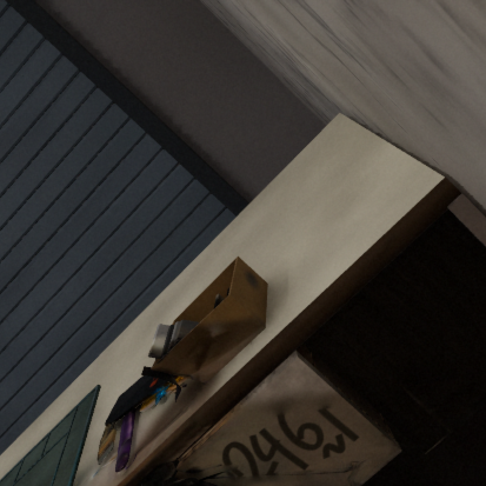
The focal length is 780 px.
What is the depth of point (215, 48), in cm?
258.3
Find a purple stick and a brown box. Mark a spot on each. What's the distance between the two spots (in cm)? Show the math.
Purple stick: at (125, 428), depth: about 93.8 cm
Brown box: at (217, 347), depth: about 84.1 cm
Difference in the image plane: about 15.0 cm
Depth difference = 93.8 - 84.1 = 9.7 cm
Straight-line distance = sqrt(difference in the image plane^2 + depth difference^2) = sqrt(15.0^2 + 9.7^2) = 17.9 cm
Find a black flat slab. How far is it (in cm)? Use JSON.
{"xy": [127, 400], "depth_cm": 99.7}
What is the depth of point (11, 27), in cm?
255.2
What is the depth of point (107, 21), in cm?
256.3
